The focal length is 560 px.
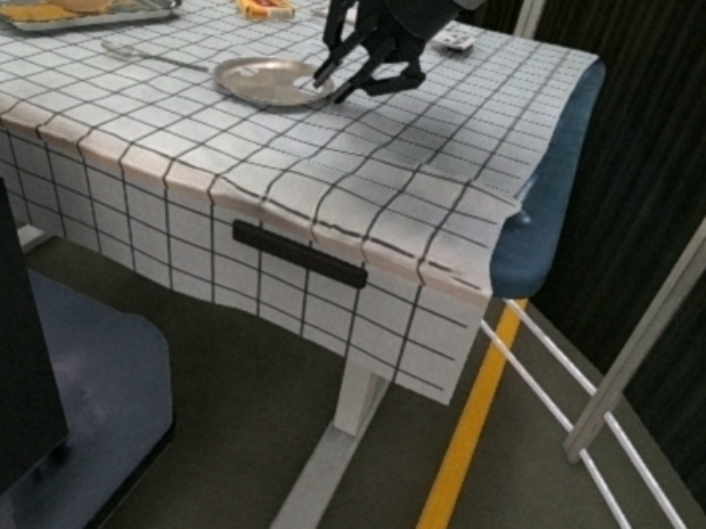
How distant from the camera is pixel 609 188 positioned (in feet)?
3.39

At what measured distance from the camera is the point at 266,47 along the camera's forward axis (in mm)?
769

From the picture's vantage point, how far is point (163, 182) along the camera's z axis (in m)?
0.49

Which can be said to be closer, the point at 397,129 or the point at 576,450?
the point at 397,129

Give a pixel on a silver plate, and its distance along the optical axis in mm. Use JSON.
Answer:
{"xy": [271, 90], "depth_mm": 643}

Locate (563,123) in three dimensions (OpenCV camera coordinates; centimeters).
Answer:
(25.4, -17.2, 70.0)

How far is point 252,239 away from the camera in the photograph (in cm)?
47.6

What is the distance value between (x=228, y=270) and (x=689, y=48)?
2.568 feet

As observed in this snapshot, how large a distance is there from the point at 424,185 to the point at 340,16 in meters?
0.21

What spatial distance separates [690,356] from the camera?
2.990 ft

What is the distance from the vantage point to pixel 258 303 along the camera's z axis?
0.53 meters

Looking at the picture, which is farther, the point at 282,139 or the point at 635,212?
the point at 635,212

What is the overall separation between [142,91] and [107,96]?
3.7 cm

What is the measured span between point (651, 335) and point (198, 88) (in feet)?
2.71

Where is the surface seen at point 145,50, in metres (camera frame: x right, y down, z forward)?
(-0.262, -0.271, 0.694)

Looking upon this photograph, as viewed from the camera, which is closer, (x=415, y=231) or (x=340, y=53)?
(x=415, y=231)

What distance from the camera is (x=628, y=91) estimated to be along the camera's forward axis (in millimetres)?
971

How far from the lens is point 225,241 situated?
1.642 ft
